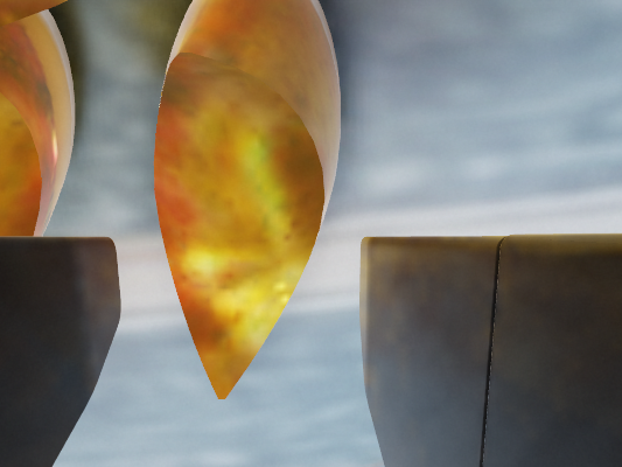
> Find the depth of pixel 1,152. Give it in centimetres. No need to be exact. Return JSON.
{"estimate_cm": 10}
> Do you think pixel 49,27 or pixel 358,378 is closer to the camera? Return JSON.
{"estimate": "pixel 49,27"}
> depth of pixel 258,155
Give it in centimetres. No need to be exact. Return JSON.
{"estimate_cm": 10}
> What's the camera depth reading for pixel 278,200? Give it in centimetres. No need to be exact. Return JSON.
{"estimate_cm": 10}
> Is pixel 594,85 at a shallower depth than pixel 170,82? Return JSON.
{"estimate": false}
